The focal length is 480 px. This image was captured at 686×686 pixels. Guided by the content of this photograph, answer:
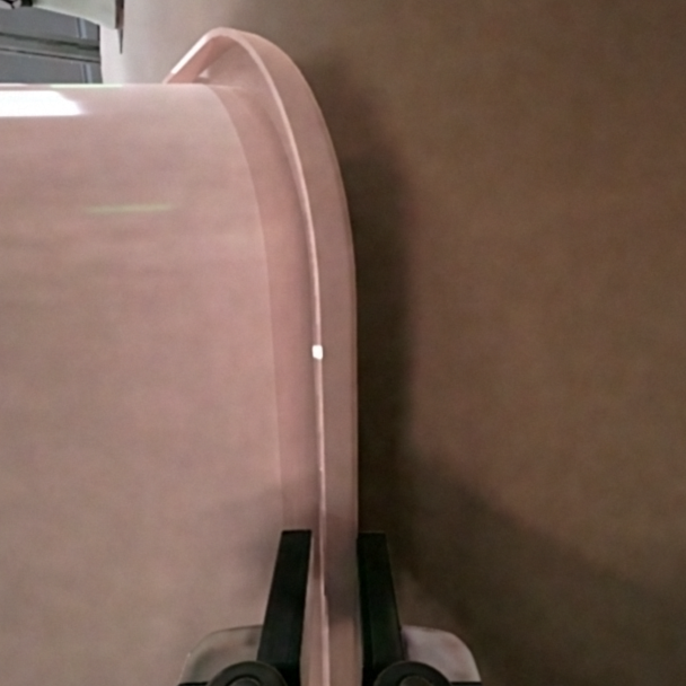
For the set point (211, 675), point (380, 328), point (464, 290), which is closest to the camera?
point (211, 675)

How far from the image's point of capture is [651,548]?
6.3 centimetres

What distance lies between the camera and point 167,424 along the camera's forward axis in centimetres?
9.5

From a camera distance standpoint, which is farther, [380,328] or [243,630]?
[380,328]

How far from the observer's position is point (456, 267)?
9.4cm

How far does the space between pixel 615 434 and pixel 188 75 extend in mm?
150

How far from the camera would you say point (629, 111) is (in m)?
0.062

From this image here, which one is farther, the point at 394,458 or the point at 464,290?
the point at 394,458

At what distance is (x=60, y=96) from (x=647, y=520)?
0.410 feet

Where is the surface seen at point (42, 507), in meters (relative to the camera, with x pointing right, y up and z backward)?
(-0.056, -0.031, -0.088)

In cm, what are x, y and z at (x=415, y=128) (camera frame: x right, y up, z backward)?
(1.5, 4.4, -10.2)

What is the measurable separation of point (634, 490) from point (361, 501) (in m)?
0.089

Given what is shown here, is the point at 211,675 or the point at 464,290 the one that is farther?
the point at 464,290

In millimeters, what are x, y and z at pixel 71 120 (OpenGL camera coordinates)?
(-51, 41, -92)

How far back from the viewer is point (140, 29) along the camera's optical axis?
0.470 metres

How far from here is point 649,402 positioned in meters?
0.062

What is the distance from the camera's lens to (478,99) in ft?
0.279

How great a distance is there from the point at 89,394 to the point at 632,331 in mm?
89

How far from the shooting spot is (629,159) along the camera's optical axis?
0.062 meters

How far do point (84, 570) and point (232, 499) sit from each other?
31mm

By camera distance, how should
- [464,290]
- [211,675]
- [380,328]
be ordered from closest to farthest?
[211,675] < [464,290] < [380,328]

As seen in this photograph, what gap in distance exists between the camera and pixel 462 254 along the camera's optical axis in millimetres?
92
